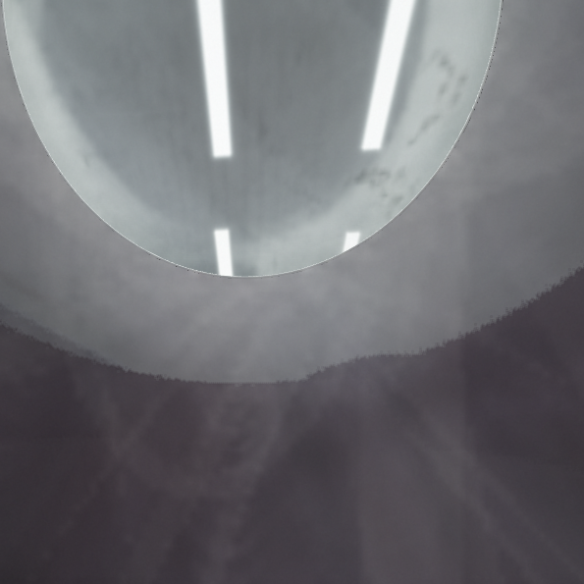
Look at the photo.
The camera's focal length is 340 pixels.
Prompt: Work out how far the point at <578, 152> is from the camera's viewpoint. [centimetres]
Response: 5.6 cm

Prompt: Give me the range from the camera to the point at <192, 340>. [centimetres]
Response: 7.5 cm

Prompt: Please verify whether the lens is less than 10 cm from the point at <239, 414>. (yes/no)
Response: yes

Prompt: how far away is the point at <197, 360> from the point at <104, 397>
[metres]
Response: 0.021 m

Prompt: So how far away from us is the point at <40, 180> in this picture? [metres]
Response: 0.059 m

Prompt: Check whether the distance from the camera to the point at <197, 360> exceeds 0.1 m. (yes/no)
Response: no

